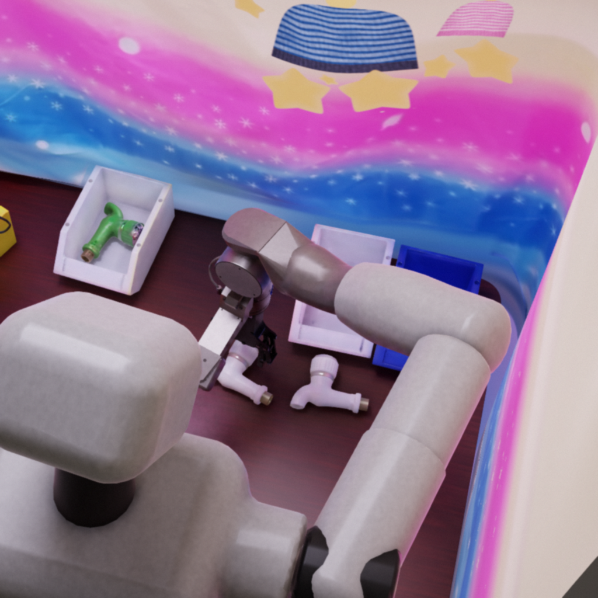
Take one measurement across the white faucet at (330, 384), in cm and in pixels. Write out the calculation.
Actual span ≈ 7.1 cm
Edge pixels: (329, 406), (332, 356)
Span in pixels = √((332 - 329)² + (406 - 356)²) = 50 px
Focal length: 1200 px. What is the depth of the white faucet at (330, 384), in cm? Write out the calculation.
Distance from the camera = focal length · actual span / span in pixels = 1200 · 7.1 / 50 = 170.4 cm
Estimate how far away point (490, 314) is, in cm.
121.8
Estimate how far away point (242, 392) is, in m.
1.687
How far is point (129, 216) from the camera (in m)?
1.862
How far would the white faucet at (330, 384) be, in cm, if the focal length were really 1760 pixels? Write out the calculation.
Distance from the camera = focal length · actual span / span in pixels = 1760 · 7.1 / 50 = 249.9 cm
